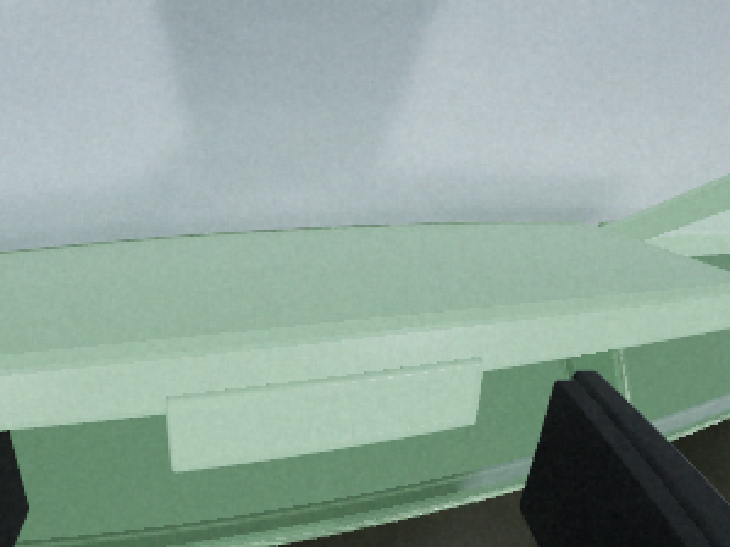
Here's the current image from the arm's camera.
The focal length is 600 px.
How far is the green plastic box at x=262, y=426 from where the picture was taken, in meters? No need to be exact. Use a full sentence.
From the lens, the green plastic box at x=262, y=426 is about 0.06 m away.

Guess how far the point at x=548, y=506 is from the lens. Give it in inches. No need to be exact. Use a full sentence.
The range from the camera to the point at x=548, y=506 is 3 in.

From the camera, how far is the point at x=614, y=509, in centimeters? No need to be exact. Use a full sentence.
The z-distance from the camera to the point at x=614, y=509 is 6 cm.

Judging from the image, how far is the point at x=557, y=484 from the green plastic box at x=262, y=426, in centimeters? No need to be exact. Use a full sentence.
The green plastic box at x=262, y=426 lies at a distance from the point at x=557, y=484 of about 4 cm.

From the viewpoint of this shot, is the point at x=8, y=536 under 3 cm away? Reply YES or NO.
NO.

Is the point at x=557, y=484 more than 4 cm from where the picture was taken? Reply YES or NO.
YES.

